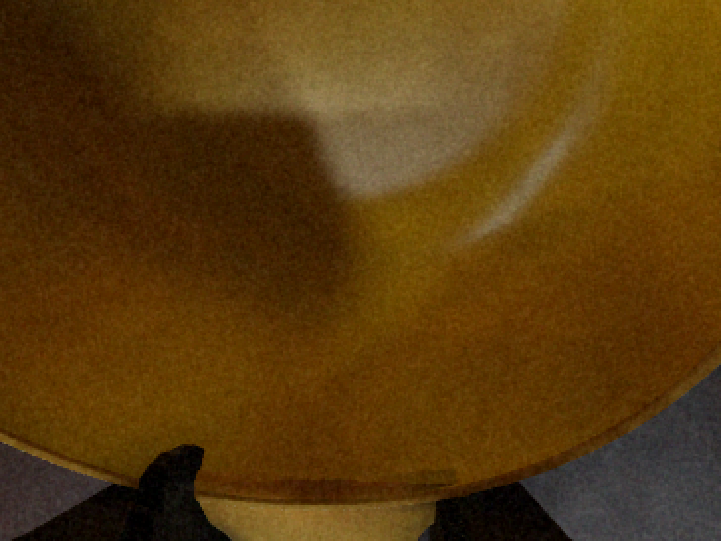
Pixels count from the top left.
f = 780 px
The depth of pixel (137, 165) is 8 cm.
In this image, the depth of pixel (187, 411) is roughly 7 cm.
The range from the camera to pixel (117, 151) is 8 cm.
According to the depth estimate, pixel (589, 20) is 6 cm from the camera.
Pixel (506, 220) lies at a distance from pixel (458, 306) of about 1 cm.
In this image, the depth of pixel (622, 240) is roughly 7 cm.
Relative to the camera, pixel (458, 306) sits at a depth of 8 cm.
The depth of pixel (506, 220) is 8 cm.
